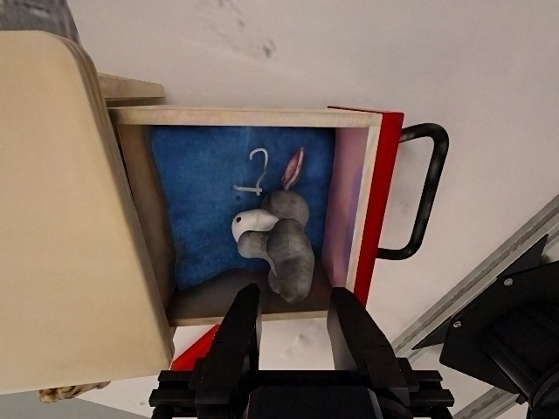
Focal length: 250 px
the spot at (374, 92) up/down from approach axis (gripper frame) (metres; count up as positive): 0.099
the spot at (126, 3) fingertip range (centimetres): 20.0
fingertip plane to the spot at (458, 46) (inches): 4.4
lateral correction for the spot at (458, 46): right
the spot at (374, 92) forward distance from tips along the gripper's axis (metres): 0.107
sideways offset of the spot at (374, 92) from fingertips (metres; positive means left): -0.062
